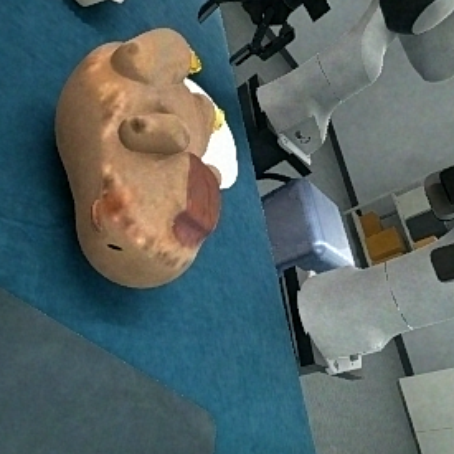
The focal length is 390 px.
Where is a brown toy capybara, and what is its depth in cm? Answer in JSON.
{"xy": [124, 170], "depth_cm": 30.1}
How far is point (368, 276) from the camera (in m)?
0.599
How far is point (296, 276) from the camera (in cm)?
67.0
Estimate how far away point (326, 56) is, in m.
0.785
